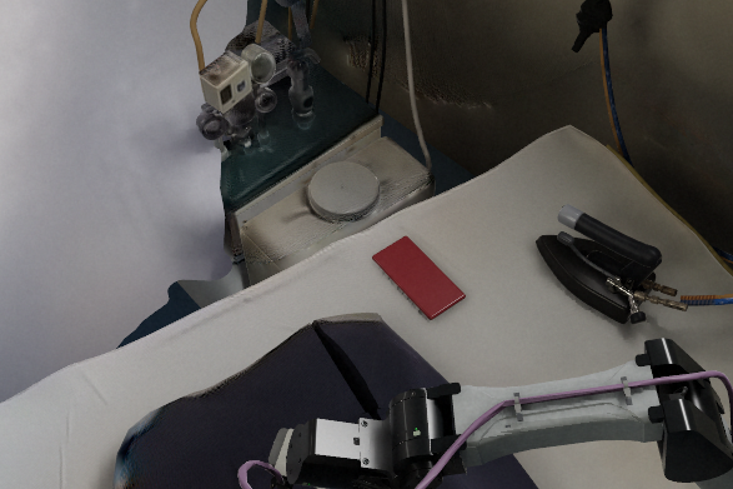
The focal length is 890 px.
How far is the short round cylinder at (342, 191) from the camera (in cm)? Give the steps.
Real span ≈ 13.1 cm
Edges: (308, 191), (380, 191)
Span in the image = 380 - 308 = 72 px
Depth = focal length · real span / span in the image = 890 · 13.1 / 72 = 161.9 cm
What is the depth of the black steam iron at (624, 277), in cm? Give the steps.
Real span ≈ 23.8 cm
Edges: (551, 235), (682, 311)
Span in the image = √((682 - 551)² + (311 - 235)²) = 151 px
Depth = focal length · real span / span in the image = 890 · 23.8 / 151 = 140.3 cm
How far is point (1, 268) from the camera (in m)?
1.357
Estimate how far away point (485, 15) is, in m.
2.098
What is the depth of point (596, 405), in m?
0.776
